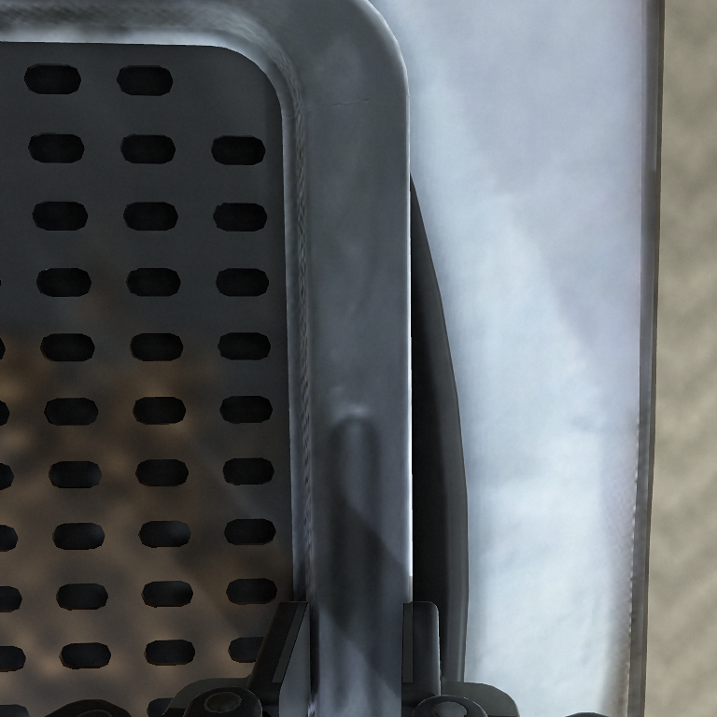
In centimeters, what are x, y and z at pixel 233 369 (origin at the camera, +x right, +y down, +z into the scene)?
(-2.6, 0.2, 15.4)

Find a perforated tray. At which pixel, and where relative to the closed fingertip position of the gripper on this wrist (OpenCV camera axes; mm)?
[327,373], offset (-6, -59, -12)

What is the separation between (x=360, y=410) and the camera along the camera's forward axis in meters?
0.147

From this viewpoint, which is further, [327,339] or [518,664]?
[518,664]

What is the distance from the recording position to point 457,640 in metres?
0.169

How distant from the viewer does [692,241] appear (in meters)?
0.170

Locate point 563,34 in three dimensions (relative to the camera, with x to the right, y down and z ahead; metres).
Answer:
(0.046, -0.072, 0.163)

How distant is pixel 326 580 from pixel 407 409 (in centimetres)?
3.9

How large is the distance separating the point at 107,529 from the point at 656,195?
14.4cm

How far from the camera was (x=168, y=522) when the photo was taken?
0.571ft

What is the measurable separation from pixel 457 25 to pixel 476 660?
15.1cm

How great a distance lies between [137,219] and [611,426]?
12.0 centimetres

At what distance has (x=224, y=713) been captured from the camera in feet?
0.362

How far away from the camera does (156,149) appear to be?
16.2 centimetres

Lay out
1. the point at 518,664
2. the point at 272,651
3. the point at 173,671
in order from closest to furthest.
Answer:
the point at 272,651 → the point at 173,671 → the point at 518,664

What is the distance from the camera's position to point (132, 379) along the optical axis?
6.03 inches

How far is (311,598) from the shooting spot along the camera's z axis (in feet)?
0.504

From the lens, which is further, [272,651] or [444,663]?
[444,663]
